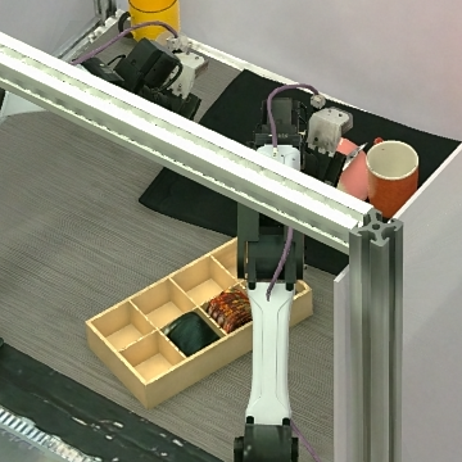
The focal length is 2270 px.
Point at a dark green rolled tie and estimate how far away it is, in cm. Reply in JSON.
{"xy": [193, 327], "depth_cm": 338.1}
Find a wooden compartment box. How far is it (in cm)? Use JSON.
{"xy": [152, 376], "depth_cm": 339.1}
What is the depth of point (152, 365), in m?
3.41
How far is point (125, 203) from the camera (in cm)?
366.8
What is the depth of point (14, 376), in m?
3.41
